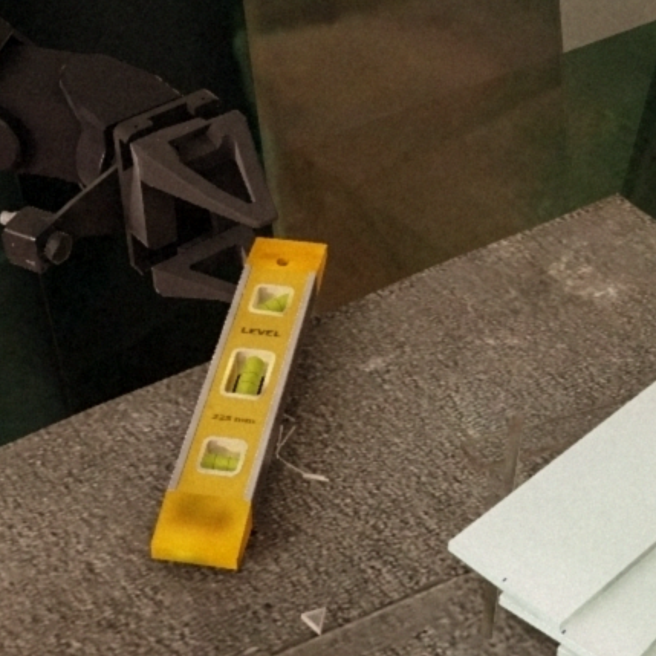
**How far away from the viewer does the yellow spirit level at (188, 534) sit? Use inches.**
25.9 inches

**What's the camera depth reading for the surface at (115, 402)? Use inches.**
29.1 inches

**Which of the surface at (334, 401) or the surface at (103, 37) is the shorter distance from the camera?**
the surface at (334, 401)

**distance from camera to the surface at (653, 361)? Use inches.**
29.9 inches

**Quick check: how far is the surface at (653, 361) from the yellow spirit level at (188, 534)? Use inches.**
10.2 inches

**In three-dimensional space, how far apart are the surface at (115, 402) and the surface at (138, 361)? Use inches.**
28.3 inches

